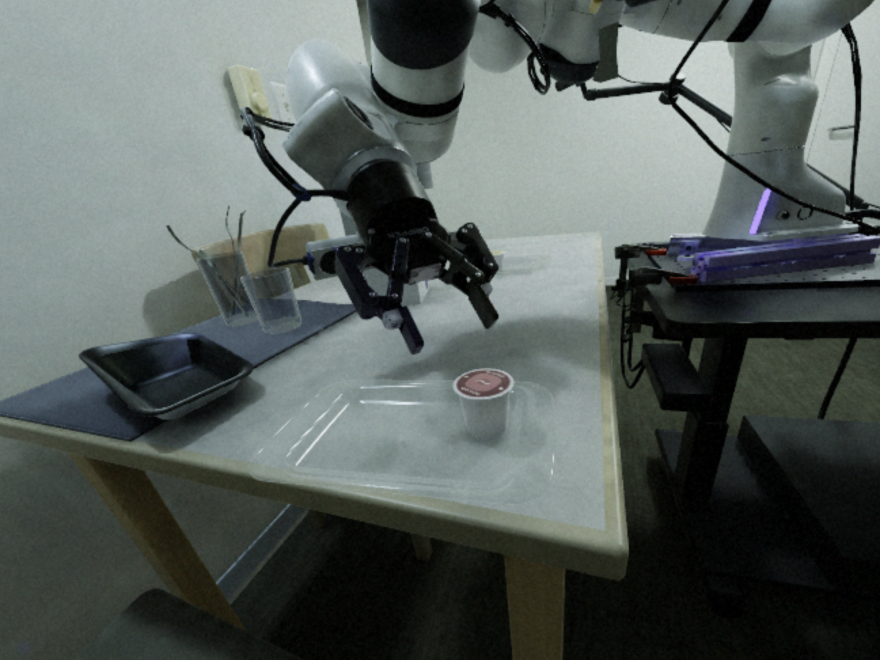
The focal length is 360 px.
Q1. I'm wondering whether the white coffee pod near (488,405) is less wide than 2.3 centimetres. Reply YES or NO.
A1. NO.

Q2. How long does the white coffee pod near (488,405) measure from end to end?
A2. 6.0 centimetres.

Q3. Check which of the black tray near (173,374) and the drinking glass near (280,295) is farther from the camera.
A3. The drinking glass.

